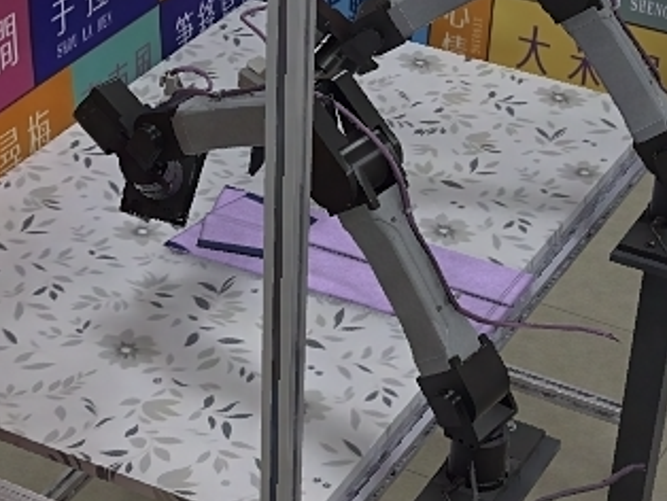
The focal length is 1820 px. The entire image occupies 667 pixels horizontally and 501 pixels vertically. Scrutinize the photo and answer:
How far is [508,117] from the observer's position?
267.0cm

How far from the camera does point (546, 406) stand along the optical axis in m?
3.32

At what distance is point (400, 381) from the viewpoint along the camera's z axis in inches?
83.32

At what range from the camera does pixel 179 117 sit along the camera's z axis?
197.2cm

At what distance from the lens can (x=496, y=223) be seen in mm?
2418

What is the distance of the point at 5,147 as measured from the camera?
247.1cm

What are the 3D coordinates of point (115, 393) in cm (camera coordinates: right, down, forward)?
(-25.0, 16.5, 208.1)

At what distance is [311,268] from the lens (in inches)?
90.28

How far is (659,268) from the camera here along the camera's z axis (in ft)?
7.67

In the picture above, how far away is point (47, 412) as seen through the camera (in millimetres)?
2050

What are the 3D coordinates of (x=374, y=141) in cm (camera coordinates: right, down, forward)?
(4.2, -11.1, 186.7)
